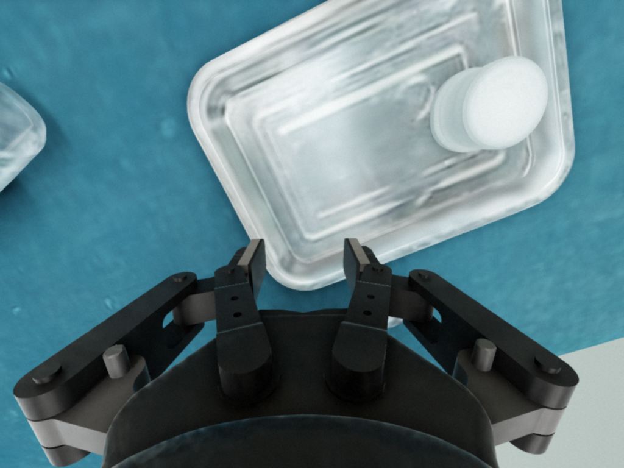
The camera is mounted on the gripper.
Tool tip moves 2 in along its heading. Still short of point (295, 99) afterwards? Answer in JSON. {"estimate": true}
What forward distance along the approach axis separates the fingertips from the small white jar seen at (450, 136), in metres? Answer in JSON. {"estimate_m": 0.059}
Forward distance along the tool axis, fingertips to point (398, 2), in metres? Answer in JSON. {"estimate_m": 0.074}
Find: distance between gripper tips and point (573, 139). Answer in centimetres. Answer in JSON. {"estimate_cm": 21.9}
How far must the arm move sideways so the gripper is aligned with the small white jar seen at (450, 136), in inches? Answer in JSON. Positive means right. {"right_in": 4.2}
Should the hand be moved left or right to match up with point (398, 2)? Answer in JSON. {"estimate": "right"}
